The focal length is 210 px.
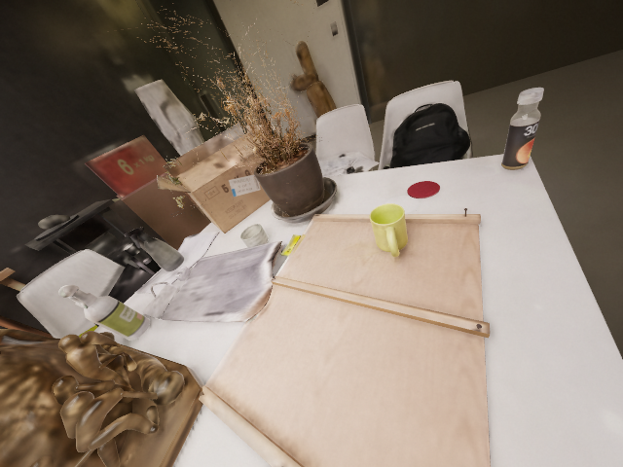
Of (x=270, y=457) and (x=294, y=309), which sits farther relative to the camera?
(x=294, y=309)

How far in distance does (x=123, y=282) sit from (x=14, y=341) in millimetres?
842

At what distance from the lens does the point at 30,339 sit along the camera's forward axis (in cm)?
51.9

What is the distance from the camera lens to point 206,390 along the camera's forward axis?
421 mm

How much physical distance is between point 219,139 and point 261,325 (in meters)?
0.860

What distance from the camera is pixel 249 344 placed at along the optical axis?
1.568 ft

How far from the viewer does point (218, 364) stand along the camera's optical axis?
470mm

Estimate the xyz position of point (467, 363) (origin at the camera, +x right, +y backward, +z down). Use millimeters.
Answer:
(236, -322, 197)

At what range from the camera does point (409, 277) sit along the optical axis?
459 mm

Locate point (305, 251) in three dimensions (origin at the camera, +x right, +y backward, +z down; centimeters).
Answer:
(-1.9, -64.4, 5.5)

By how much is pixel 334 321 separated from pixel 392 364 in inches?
5.17

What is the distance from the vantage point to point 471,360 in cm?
32.3

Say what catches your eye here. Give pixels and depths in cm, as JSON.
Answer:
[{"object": "dark plant pot", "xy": [281, 167], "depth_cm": 71.7}, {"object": "grey sheet", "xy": [228, 275], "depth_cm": 67.7}, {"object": "white chair", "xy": [348, 127], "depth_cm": 154.8}, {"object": "yellow-green mug", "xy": [393, 217], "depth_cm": 53.5}, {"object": "white bottle", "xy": [113, 310], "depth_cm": 58.0}]

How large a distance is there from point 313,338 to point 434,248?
0.336 m

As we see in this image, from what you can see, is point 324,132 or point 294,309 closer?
point 294,309

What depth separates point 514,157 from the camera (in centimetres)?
56.4

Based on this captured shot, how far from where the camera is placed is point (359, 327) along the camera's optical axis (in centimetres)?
41.9

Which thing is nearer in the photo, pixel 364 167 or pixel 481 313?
pixel 481 313
